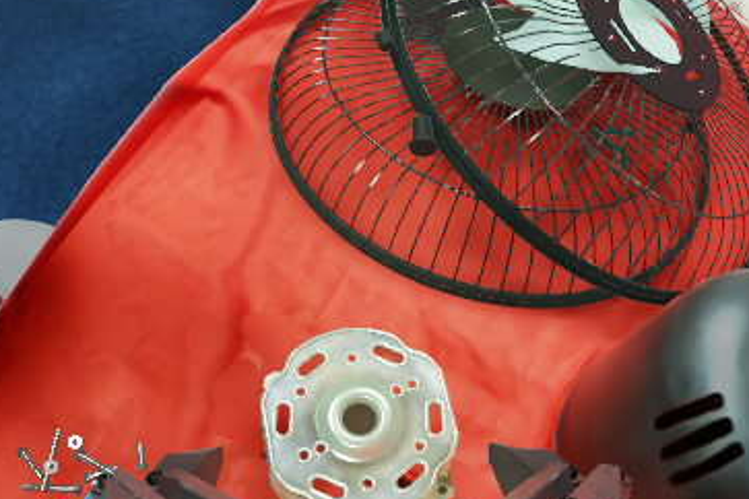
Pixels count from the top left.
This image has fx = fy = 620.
Is the tool tip left of the point at (x=694, y=25)? Answer in JSON.
Answer:
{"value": true}
Distance and direction, both horizontal and vertical, from the gripper's aim to the point at (x=545, y=27) in mm? Answer in JSON. Use signs: + is left and up.
Answer:
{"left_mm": -87, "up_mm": 174}
how far do I still have to push forward to be even with the point at (x=545, y=27)
[mm] Answer in JSON.
Answer:
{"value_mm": 26}
In the picture from the camera on the wrist, what's the up/down difference between the point at (x=694, y=25) and the gripper's direction line in mm? Answer in JSON. Count up as positive.
Answer:
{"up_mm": 203}
